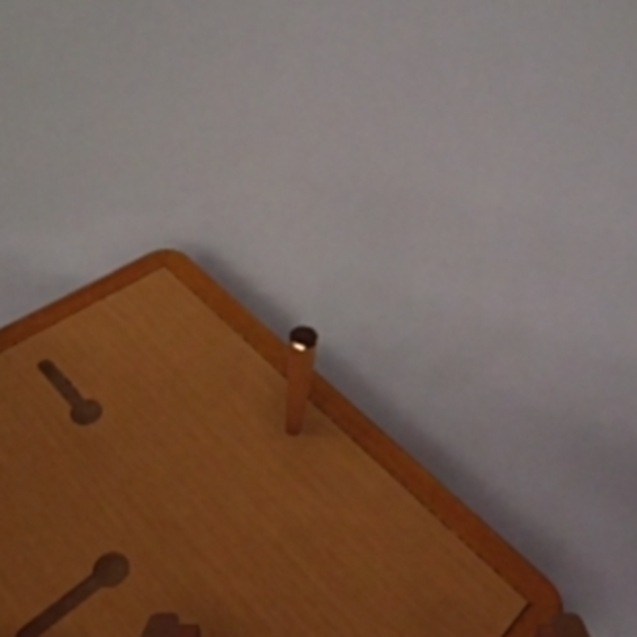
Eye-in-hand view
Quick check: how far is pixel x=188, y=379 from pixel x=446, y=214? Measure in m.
I'd say 0.094 meters.
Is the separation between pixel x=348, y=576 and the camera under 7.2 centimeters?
nope
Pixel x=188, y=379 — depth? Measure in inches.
About 7.9 inches.
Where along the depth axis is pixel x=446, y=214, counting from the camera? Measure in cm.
Approximately 20.7 centimeters.
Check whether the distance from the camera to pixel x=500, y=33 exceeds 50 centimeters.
nope
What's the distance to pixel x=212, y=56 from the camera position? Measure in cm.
About 25.5 centimeters.
